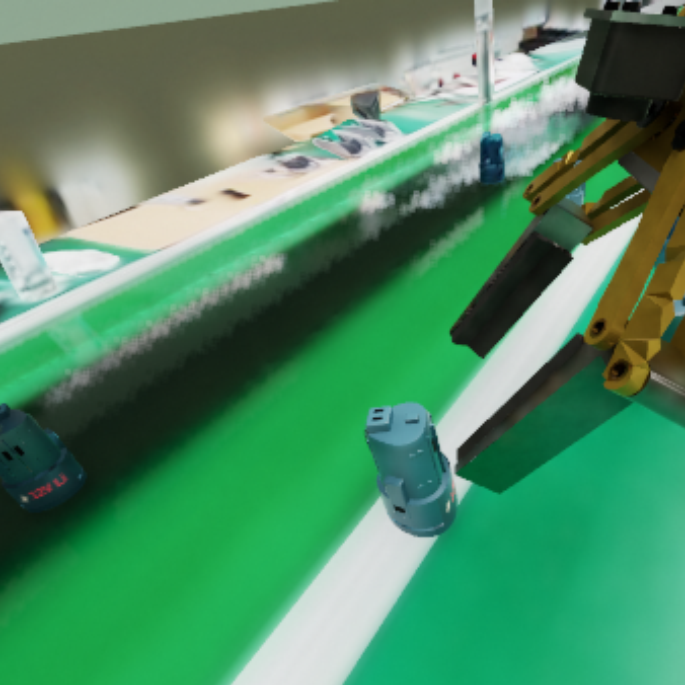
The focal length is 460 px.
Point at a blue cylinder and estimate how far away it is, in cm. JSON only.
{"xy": [402, 452], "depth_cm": 23.2}
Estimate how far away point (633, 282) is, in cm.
12.1
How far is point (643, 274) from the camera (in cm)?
12.1
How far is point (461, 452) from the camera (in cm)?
17.7
